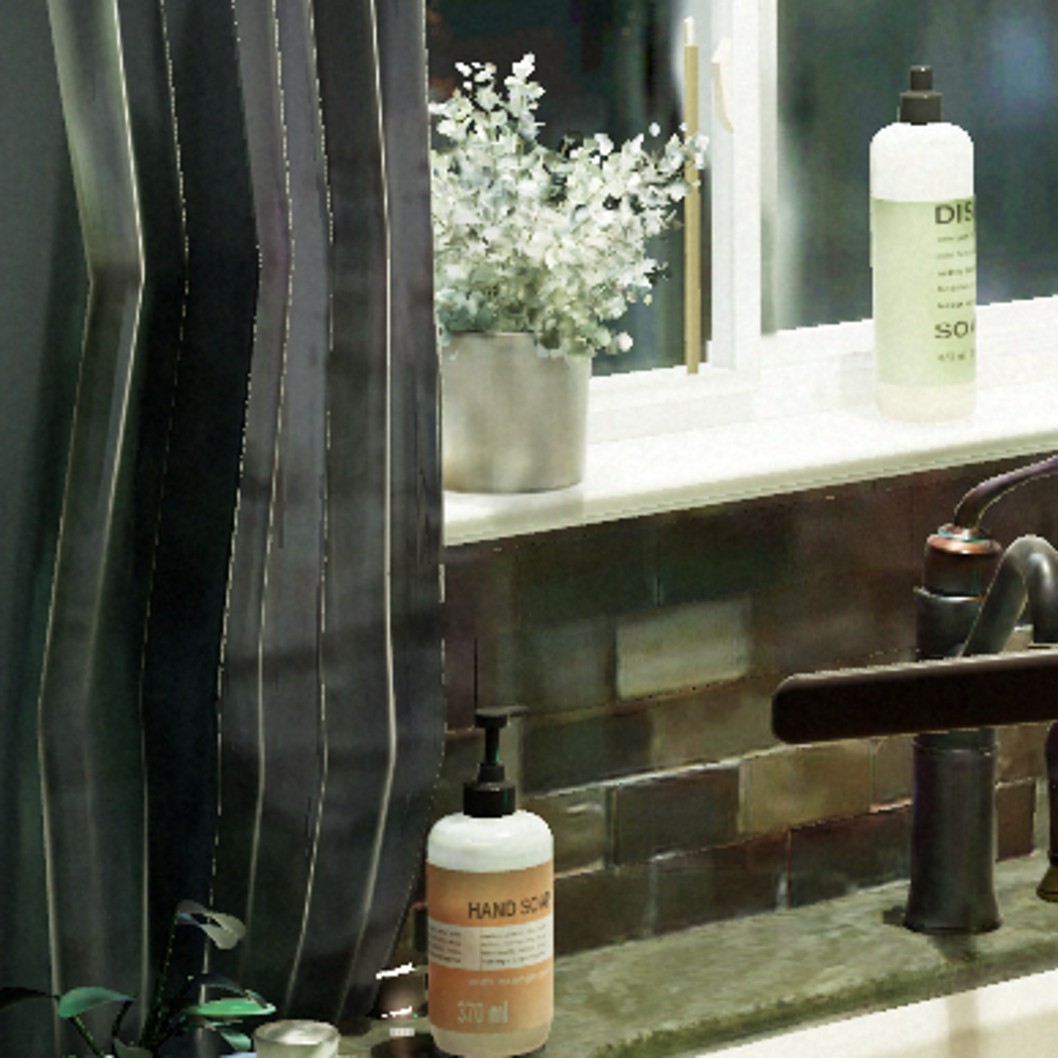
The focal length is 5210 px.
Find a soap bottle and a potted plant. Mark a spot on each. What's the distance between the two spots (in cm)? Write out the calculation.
Soap bottle: pixel (925, 309), depth ≈ 312.6 cm
Potted plant: pixel (505, 440), depth ≈ 289.2 cm
Gap across the image ≈ 23.8 cm
Depth gap = 312.6 − 289.2 = 23.4 cm
Straight-line distance = √(gap across the image² + depth gap²) = √(23.8² + 23.4²) = 33.4 cm
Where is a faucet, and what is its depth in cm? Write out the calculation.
Pixel: (953, 846)
Edges: (910, 834), (994, 832)
Size in pixels = √((994 − 910)² + (834 − 832)²) = 84 px
Actual size ≈ 4.9 cm
Depth = focal length × actual size / size in pixels = 5210 × 4.9 / 84 = 303.9 cm
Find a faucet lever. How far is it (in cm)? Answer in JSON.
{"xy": [972, 563], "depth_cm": 300.2}
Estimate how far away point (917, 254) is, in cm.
312.2
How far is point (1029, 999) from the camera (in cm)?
301.2
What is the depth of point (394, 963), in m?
2.853
